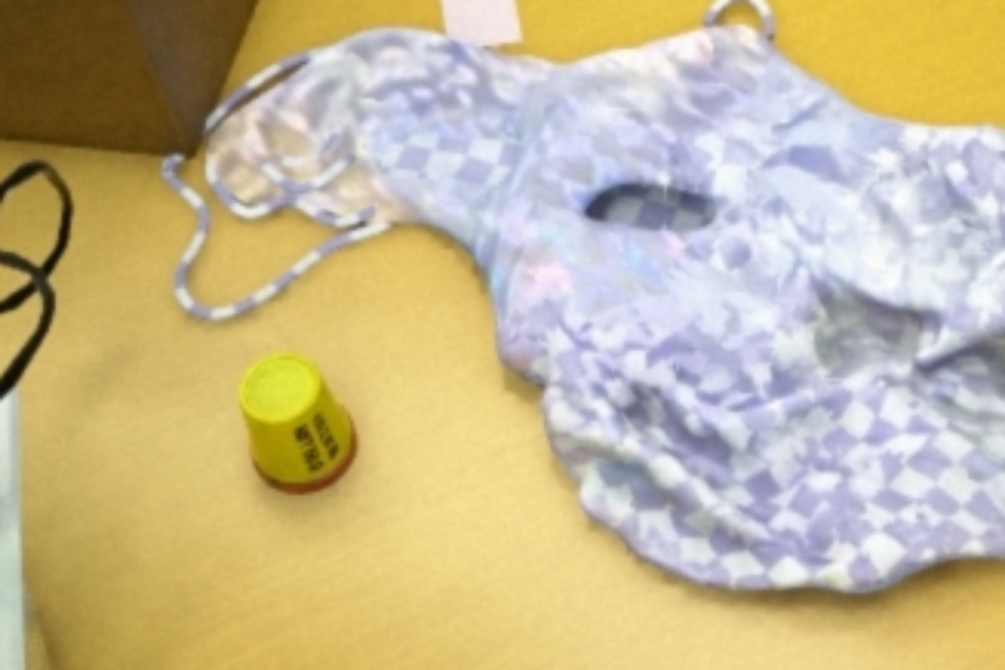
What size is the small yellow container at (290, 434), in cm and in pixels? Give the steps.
Real size ~ 6.2 cm
Edge pixels: (273, 355), (314, 479)
Apparent size = sqrt((314 - 273)**2 + (479 - 355)**2) = 131 px
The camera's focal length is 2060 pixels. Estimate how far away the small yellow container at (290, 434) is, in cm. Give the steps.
Distance = focal length * real size / apparent size = 2060 * 6.2 / 131 = 97.5 cm
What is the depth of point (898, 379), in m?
0.973
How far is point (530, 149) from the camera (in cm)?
106.2
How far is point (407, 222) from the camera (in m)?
1.063
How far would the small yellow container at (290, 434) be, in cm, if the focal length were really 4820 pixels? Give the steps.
Distance = focal length * real size / apparent size = 4820 * 6.2 / 131 = 228.1 cm
